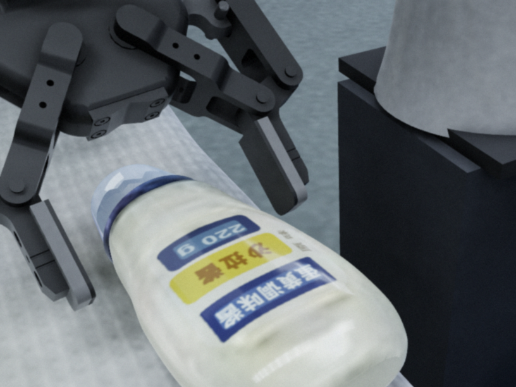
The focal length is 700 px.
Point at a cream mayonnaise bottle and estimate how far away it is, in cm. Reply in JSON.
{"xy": [272, 358], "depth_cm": 21.2}
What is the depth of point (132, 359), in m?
0.271
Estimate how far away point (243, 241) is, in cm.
25.3
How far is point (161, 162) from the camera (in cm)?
39.1
